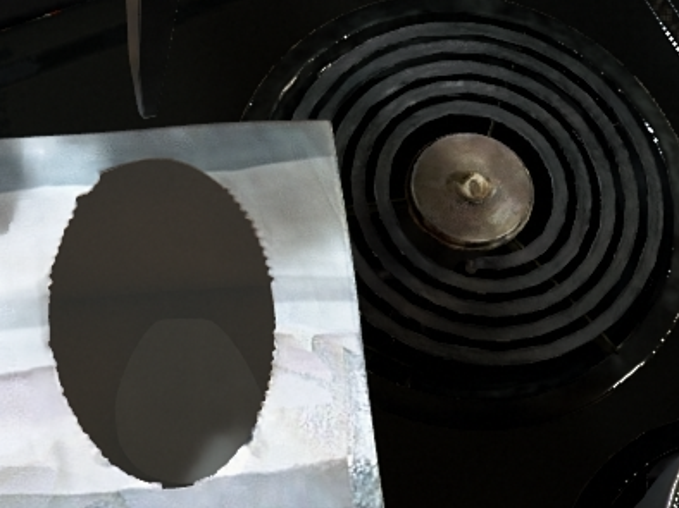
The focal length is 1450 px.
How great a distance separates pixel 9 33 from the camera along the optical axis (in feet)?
2.360

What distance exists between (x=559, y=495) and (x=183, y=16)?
0.987 ft

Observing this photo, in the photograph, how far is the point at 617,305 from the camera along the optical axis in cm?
70.2

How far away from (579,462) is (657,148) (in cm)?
16.9

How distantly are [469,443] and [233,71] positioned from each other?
0.723 ft

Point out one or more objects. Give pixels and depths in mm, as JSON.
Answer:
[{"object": "tissue box", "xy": [230, 264], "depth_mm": 413}]

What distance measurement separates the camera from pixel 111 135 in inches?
16.78

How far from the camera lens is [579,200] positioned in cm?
72.1

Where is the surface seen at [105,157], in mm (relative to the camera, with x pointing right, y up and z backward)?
(-68, 28, -423)

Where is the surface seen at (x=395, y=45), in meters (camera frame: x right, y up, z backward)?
(0.029, 0.110, -0.765)

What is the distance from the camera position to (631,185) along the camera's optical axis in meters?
0.727

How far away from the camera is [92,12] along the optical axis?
2.393 ft

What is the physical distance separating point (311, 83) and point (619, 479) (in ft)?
0.809

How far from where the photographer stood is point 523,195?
718 millimetres

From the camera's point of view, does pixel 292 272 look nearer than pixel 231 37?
Yes

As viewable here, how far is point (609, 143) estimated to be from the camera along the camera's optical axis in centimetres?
73.5
